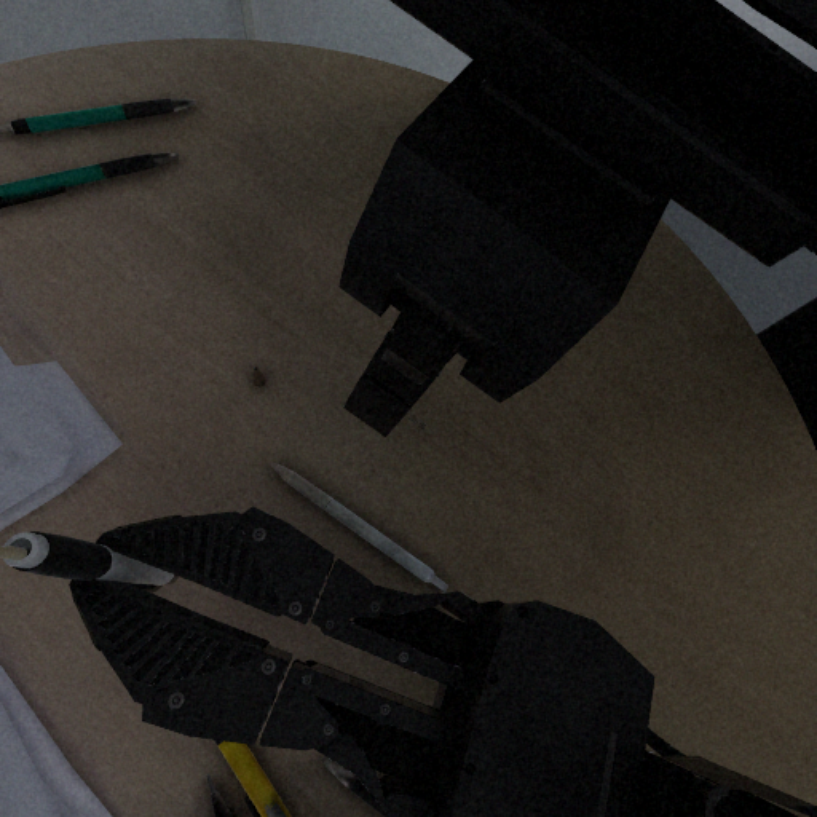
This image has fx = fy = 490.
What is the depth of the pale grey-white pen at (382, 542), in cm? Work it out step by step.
Actual size: about 13.7 cm
Edges: (269, 462), (446, 588)
Size in pixels = sqrt((446 - 269)^2 + (588 - 462)^2) = 217 px
Distance = focal length * actual size / size in pixels = 490 * 13.7 / 217 = 30.9 cm
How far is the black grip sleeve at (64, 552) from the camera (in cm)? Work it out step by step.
Actual size: about 1.2 cm
Edges: (60, 577), (67, 536)
Size in pixels = sqrt((67 - 60)^2 + (577 - 536)^2) = 42 px
Distance = focal length * actual size / size in pixels = 490 * 1.2 / 42 = 14.0 cm
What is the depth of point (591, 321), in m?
0.101
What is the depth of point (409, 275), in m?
0.111
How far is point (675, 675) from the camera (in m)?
0.310
